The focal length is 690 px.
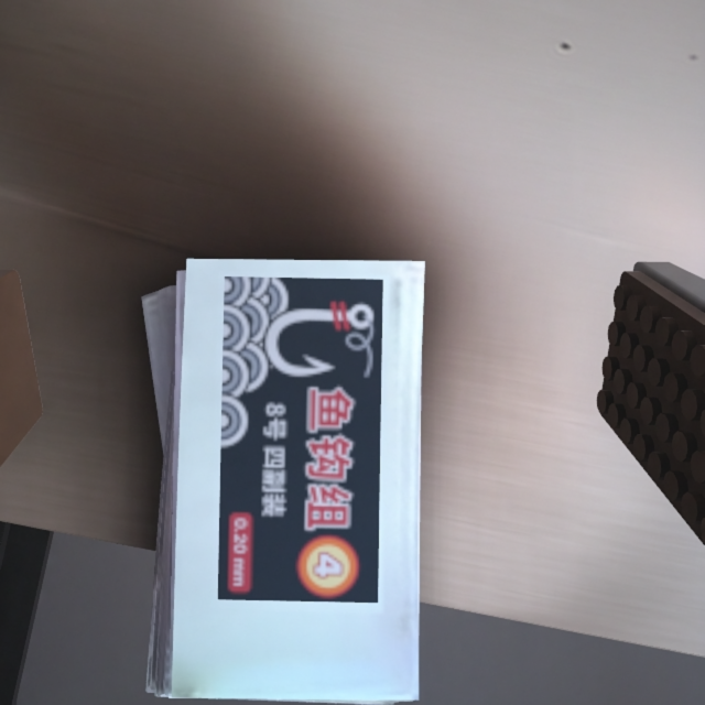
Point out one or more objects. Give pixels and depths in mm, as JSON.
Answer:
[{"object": "label card", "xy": [296, 582], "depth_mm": 129}]

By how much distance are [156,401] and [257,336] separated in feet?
0.103

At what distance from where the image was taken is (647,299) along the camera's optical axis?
0.265 ft

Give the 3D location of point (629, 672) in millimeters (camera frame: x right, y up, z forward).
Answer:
(356, -411, 891)

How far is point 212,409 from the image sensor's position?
0.426ft

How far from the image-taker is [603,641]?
2.924 feet

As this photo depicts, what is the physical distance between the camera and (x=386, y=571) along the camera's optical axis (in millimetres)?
129

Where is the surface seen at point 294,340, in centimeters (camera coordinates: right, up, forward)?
(-1.1, 0.2, 13.0)

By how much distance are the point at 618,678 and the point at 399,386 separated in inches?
36.45

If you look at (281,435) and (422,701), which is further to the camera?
(422,701)

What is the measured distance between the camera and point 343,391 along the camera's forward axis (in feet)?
0.425

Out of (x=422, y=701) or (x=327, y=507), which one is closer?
(x=327, y=507)

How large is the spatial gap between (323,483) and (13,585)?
56.1 centimetres

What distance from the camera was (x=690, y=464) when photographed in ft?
0.234

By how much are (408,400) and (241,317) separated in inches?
1.37

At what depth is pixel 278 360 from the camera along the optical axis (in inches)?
5.10

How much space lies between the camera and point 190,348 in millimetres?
130

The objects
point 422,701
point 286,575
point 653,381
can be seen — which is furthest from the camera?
point 422,701
